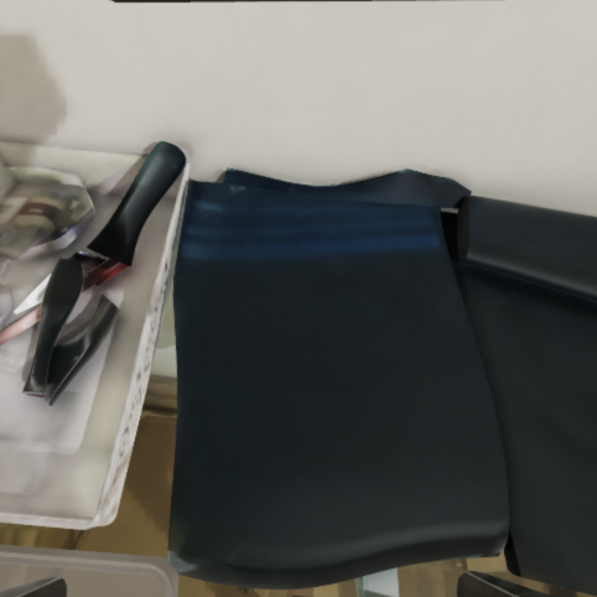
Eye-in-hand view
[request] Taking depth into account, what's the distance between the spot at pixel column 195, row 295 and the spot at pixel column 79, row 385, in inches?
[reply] Close to 4.0 in.
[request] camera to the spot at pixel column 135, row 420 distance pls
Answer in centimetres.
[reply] Somewhere near 25.1 cm.
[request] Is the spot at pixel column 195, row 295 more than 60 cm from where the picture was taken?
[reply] nope
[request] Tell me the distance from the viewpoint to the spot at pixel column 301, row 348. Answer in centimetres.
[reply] The depth is 27.4 cm.
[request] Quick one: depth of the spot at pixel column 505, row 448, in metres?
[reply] The spot at pixel column 505, row 448 sits about 0.272 m away.
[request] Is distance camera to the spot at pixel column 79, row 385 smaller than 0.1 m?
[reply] nope
